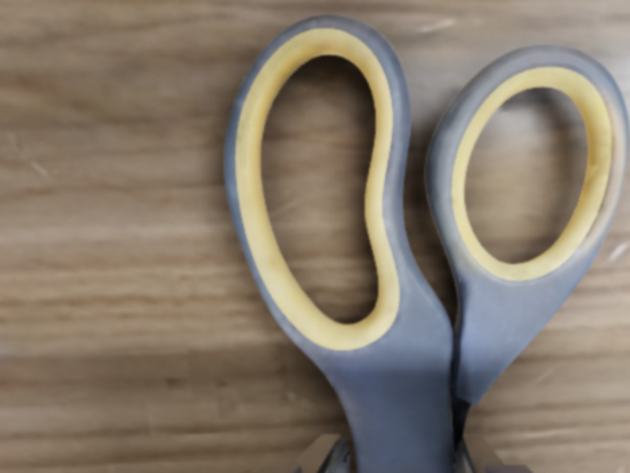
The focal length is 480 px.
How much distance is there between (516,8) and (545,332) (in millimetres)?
80

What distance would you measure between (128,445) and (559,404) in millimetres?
117

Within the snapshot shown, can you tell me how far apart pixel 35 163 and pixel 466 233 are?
0.109m

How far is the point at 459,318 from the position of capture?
0.102 metres

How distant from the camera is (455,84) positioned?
114 mm

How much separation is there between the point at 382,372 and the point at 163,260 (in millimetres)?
65

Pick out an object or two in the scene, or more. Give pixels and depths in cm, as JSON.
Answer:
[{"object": "grey scissors", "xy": [412, 406], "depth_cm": 10.3}]

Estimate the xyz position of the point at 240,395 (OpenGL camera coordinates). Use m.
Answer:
(-0.018, -0.043, -0.135)

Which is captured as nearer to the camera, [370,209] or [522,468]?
[522,468]

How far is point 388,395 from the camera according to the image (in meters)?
0.104

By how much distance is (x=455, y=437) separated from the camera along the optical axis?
0.107 m

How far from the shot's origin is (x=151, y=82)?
0.429ft

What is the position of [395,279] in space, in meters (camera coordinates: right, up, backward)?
(0.018, -0.009, -0.102)

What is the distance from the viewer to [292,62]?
105 mm

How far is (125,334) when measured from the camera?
0.460 feet

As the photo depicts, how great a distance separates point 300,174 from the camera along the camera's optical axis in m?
0.125

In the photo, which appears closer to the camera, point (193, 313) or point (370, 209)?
point (370, 209)
